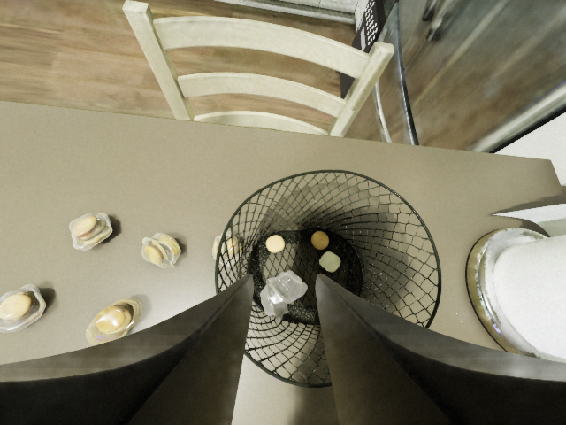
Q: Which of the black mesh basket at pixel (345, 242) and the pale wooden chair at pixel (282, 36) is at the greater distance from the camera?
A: The pale wooden chair
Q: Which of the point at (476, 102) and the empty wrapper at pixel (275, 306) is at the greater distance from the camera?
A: The point at (476, 102)
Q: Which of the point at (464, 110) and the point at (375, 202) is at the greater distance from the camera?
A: The point at (464, 110)
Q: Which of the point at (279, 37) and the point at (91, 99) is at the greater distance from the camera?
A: The point at (91, 99)
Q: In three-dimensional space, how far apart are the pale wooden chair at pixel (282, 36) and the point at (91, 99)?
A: 62.1 inches
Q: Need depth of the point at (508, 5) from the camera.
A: 17.4 inches
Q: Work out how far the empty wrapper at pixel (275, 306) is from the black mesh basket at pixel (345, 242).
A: 4.9 inches
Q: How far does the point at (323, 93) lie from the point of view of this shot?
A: 20.2 inches
